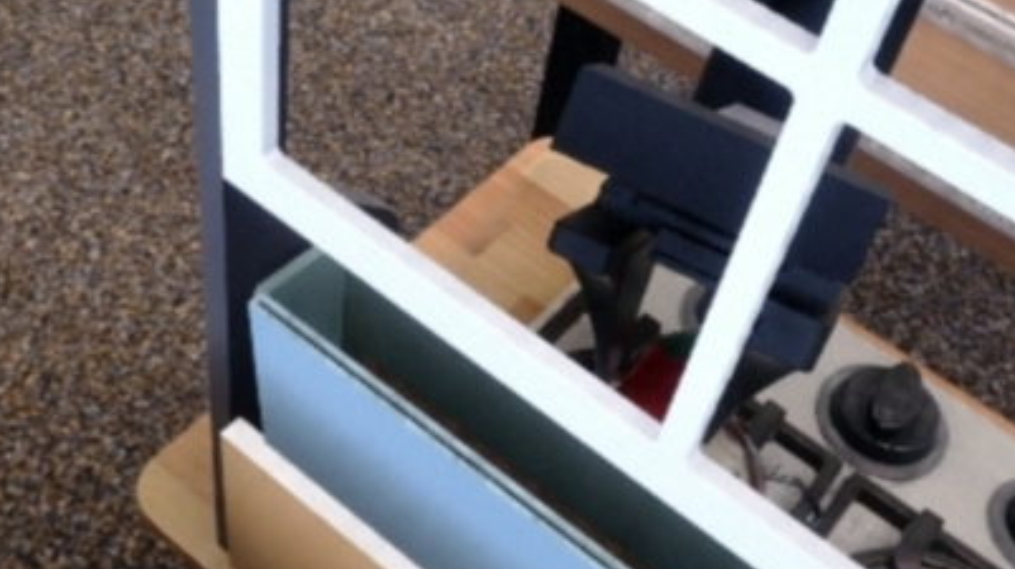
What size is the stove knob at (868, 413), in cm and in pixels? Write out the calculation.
True size ≈ 4.7 cm
Edges: (830, 413), (939, 413)
Size in pixels = 939 - 830 = 109 px
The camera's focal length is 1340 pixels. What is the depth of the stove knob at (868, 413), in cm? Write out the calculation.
Distance = focal length * true size / size in pixels = 1340 * 4.7 / 109 = 57.8 cm
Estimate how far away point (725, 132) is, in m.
0.36
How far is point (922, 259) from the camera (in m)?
1.42
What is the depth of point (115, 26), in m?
1.48
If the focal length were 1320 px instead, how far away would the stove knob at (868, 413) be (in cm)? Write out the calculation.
Distance = focal length * true size / size in pixels = 1320 * 4.7 / 109 = 56.9 cm
